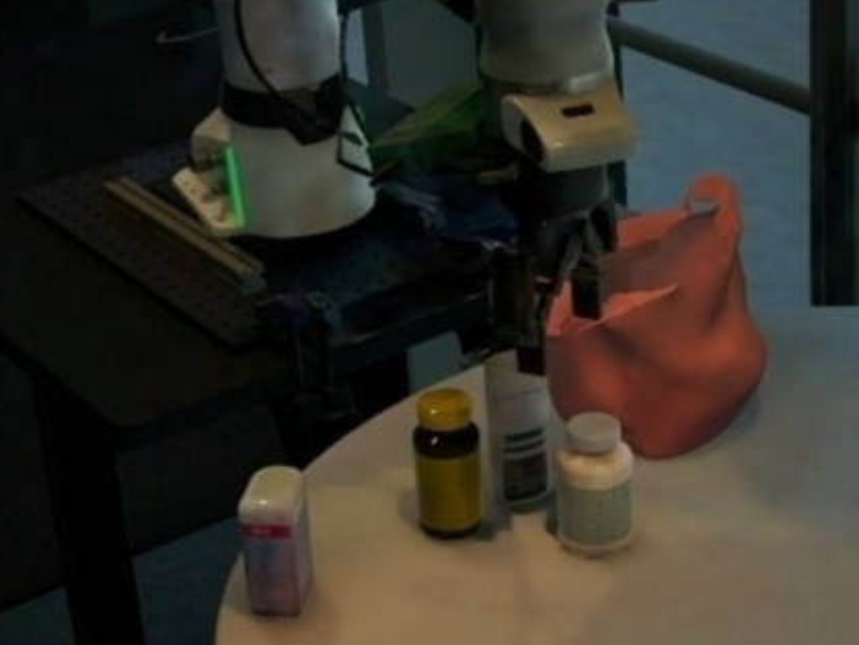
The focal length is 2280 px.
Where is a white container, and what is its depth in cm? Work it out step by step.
Pixel: (512, 420)
Edges: (487, 449), (548, 447)
Apparent size = sqrt((548 - 487)^2 + (449 - 447)^2) = 61 px
Physical size: about 4.7 cm
Depth = focal length * physical size / apparent size = 2280 * 4.7 / 61 = 175.7 cm
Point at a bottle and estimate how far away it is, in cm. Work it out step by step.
Pixel: (440, 485)
Edges: (415, 483), (482, 479)
Apparent size = sqrt((482 - 415)^2 + (483 - 479)^2) = 67 px
Physical size: about 4.9 cm
Depth = focal length * physical size / apparent size = 2280 * 4.9 / 67 = 166.7 cm
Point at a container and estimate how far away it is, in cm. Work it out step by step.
Pixel: (590, 506)
Edges: (559, 499), (632, 496)
Apparent size = sqrt((632 - 559)^2 + (499 - 496)^2) = 73 px
Physical size: about 5.3 cm
Depth = focal length * physical size / apparent size = 2280 * 5.3 / 73 = 165.5 cm
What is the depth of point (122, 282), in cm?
216.6
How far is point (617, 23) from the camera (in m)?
3.035
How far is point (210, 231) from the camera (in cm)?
214.7
